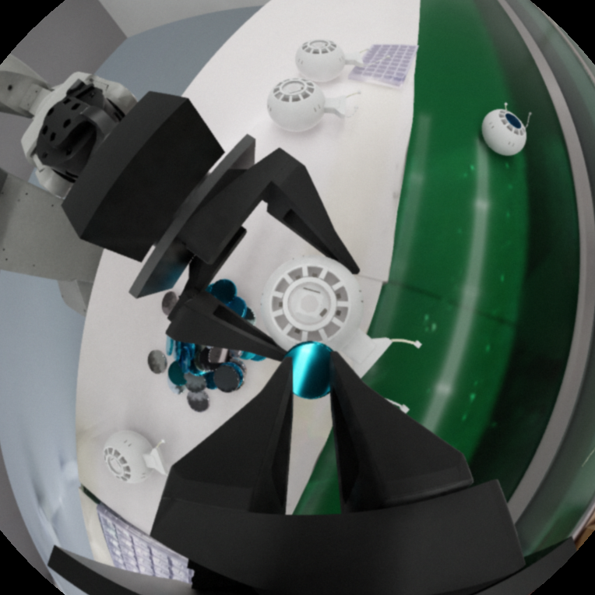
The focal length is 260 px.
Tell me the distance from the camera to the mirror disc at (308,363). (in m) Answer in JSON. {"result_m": 0.114}
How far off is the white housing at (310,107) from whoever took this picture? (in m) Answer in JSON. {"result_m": 0.212}
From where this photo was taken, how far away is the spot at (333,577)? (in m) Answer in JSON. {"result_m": 0.025}
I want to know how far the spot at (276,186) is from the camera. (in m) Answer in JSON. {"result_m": 0.121}
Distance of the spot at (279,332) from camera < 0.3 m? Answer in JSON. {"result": true}
